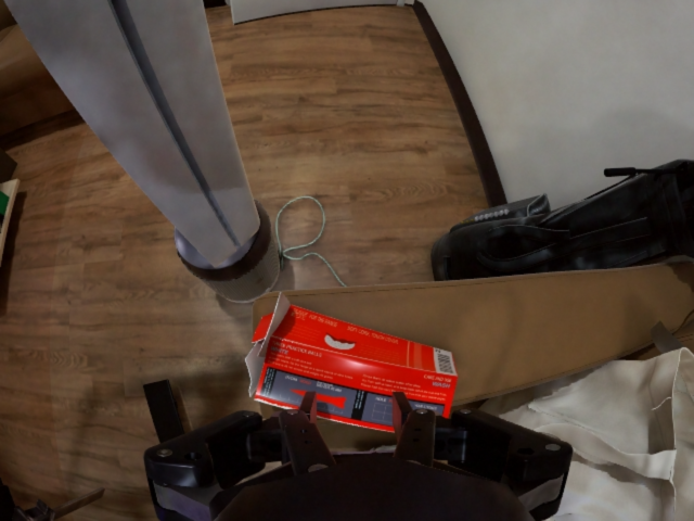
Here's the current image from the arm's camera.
Next, the distance between the white tower fan at (123, 56) and pixel (286, 301). Report lengths in inches.
8.0
What's the depth to pixel (637, 384), in inches?
8.9
Which one's nearer, pixel (253, 213) or the white tower fan at (123, 56)?
white tower fan at (123, 56)
From the camera, how far is pixel (517, 229), in inches?
23.0
